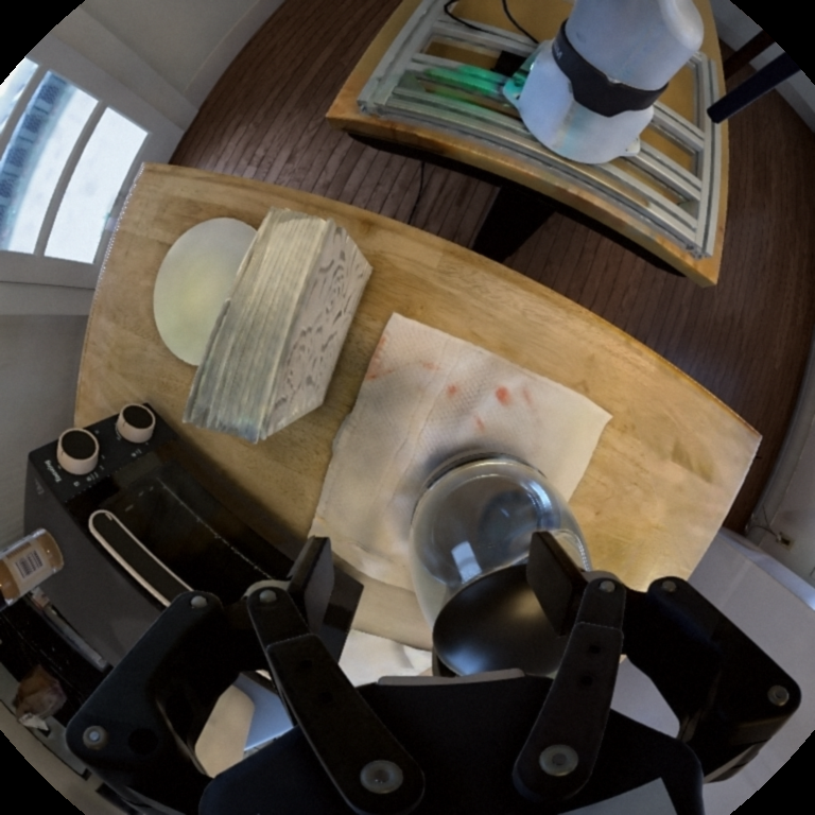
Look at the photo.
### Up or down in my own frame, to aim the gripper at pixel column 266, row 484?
down

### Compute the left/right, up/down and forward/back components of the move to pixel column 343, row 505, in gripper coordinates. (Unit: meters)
0.083 left, 0.093 down and 0.252 forward

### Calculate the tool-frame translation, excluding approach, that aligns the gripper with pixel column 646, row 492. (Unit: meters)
0.298 right and 0.088 down

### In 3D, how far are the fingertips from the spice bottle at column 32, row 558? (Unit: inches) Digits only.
13.9

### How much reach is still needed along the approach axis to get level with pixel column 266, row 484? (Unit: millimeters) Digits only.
258

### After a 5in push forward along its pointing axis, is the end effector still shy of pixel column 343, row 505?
Yes

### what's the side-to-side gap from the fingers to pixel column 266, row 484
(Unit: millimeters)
177 left

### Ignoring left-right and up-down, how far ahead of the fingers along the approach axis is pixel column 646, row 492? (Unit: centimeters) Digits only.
23.7

